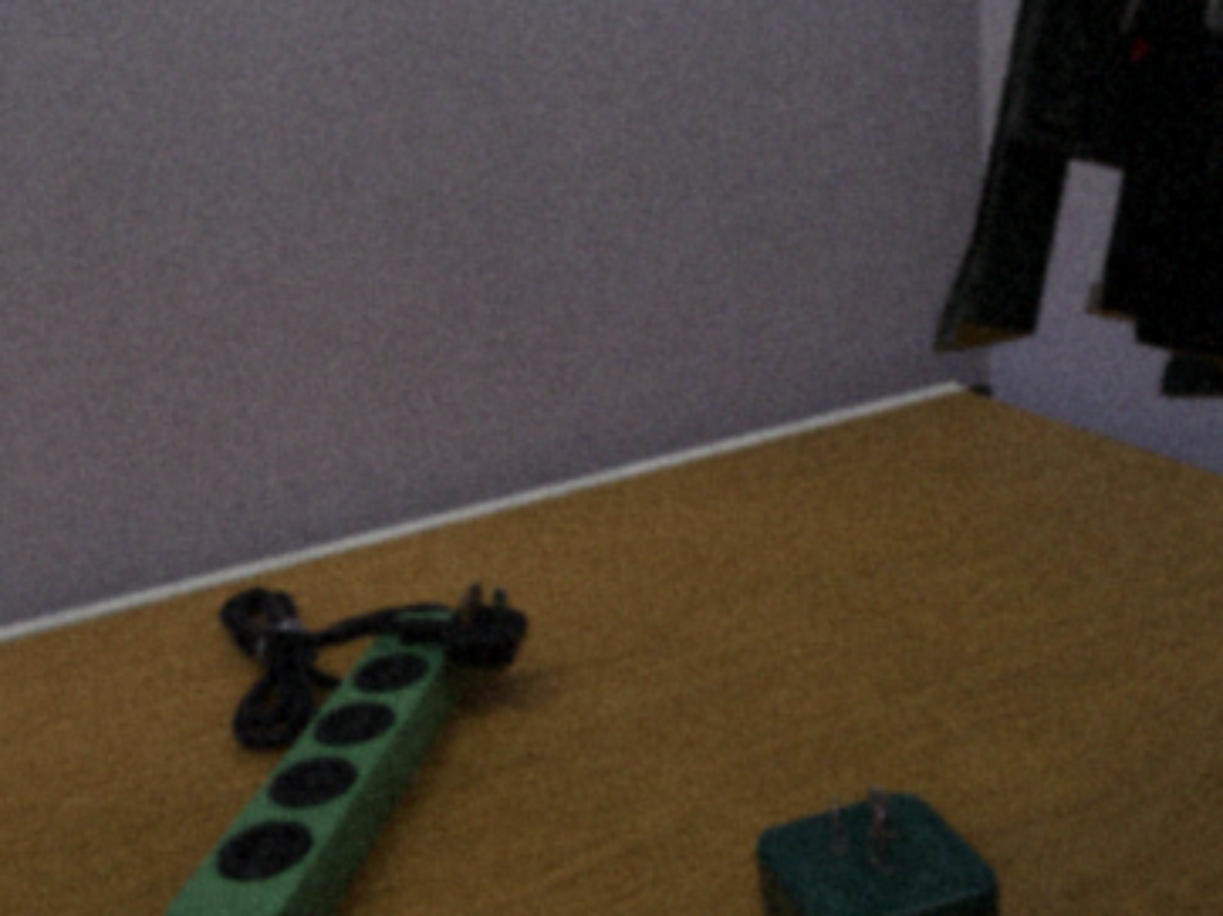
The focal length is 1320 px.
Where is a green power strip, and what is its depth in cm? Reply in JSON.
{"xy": [292, 843], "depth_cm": 48.8}
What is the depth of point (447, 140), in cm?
82.5
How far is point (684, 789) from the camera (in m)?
0.539
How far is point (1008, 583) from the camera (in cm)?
66.8
